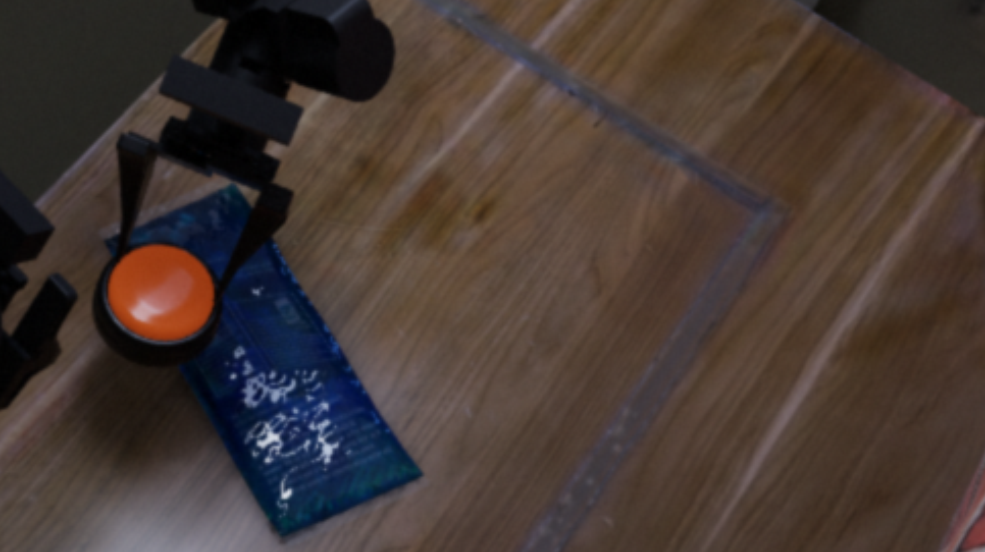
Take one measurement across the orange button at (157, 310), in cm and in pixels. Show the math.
Actual size ≈ 8.7 cm
Edges: (157, 242), (157, 366)
Size in the image = 366 - 242 = 124 px
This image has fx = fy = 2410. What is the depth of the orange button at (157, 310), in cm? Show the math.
Distance from the camera = focal length * actual size / size in the image = 2410 * 8.7 / 124 = 169.1 cm
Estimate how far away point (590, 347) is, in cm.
187.1
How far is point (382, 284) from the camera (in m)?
1.863
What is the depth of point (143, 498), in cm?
171.5
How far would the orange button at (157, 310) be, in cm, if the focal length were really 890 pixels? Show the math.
Distance from the camera = focal length * actual size / size in the image = 890 * 8.7 / 124 = 62.4 cm
